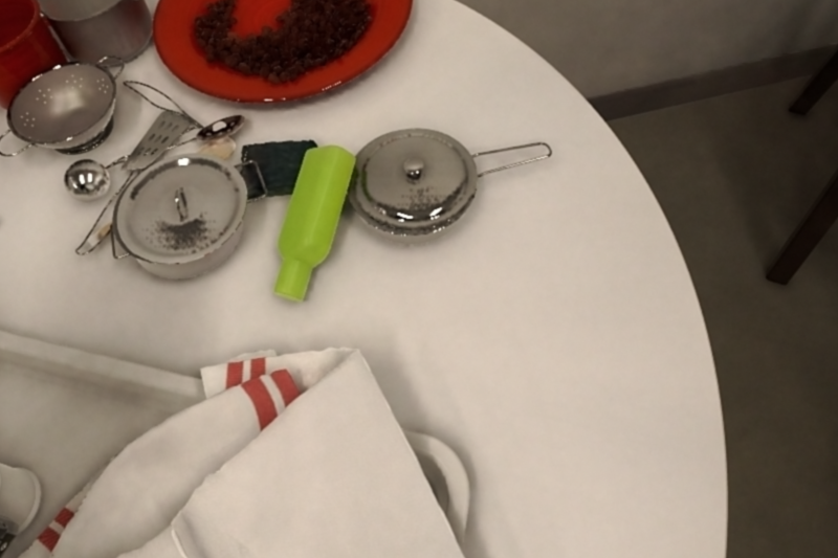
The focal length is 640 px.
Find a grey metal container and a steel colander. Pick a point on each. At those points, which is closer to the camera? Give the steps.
Grey metal container: at (107, 3), depth ≈ 67.5 cm
Steel colander: at (38, 115), depth ≈ 58.6 cm
Compare the depths: 58.6 < 67.5
Closer: steel colander
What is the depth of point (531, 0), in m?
1.10
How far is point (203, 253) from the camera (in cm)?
46.1
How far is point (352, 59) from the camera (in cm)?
58.5
